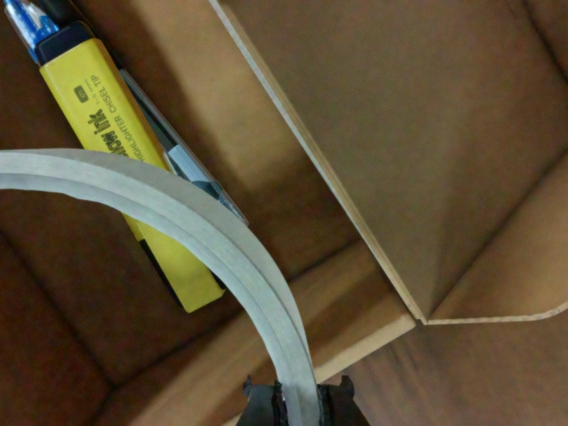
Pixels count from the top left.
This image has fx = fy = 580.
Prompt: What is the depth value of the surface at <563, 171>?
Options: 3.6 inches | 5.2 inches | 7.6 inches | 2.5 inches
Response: 7.6 inches

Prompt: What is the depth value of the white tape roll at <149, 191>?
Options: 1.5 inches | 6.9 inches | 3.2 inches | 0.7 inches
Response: 3.2 inches

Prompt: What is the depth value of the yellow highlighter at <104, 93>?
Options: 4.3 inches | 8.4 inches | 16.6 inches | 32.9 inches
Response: 8.4 inches

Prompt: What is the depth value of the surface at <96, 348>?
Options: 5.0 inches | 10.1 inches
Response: 10.1 inches

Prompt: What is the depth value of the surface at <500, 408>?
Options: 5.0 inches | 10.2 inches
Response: 10.2 inches

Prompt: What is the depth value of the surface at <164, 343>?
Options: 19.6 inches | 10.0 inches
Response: 10.0 inches

